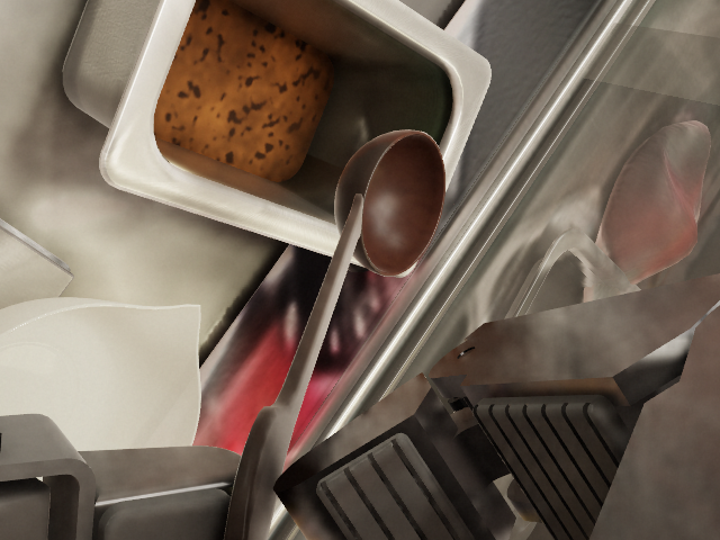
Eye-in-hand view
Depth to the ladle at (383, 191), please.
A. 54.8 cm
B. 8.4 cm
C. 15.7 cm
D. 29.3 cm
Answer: D
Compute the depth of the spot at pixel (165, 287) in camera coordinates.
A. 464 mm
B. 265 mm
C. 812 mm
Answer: A
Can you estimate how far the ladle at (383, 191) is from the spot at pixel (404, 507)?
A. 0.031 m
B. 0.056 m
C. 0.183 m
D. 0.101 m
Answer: C
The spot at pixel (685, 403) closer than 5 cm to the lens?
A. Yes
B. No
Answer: B
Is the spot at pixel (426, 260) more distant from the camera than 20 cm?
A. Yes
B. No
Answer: A
